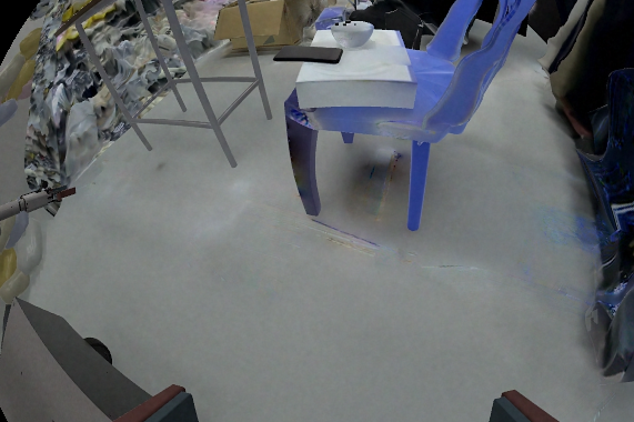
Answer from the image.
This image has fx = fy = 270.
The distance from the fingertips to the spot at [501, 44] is eighteen inches.
